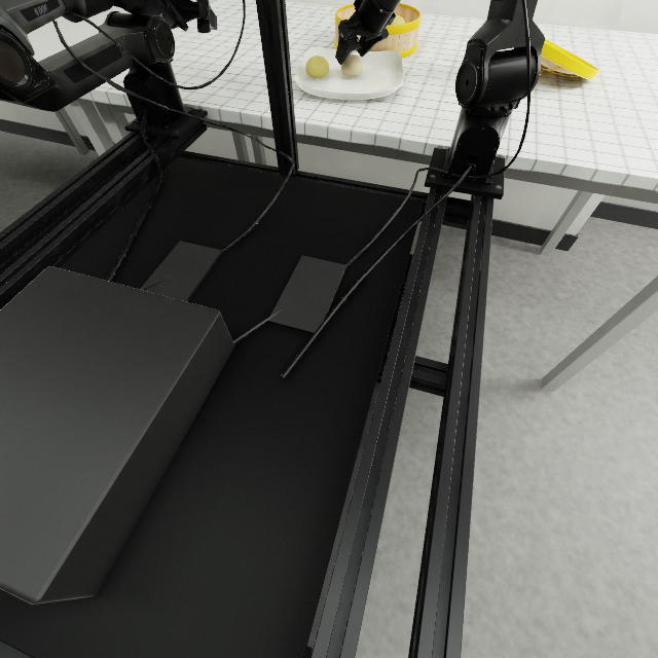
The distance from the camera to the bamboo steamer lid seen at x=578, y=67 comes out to 69.8 centimetres.
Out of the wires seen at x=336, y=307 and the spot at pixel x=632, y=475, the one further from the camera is the spot at pixel x=632, y=475.
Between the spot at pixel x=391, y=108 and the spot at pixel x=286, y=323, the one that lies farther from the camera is the spot at pixel x=391, y=108.
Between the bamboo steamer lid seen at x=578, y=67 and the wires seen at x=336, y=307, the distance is 75.5 centimetres.
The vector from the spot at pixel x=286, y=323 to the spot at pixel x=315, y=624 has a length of 58.1 centimetres.
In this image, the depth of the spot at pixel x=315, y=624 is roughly 62.5 centimetres.
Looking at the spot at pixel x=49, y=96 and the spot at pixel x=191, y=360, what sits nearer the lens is the spot at pixel x=191, y=360.
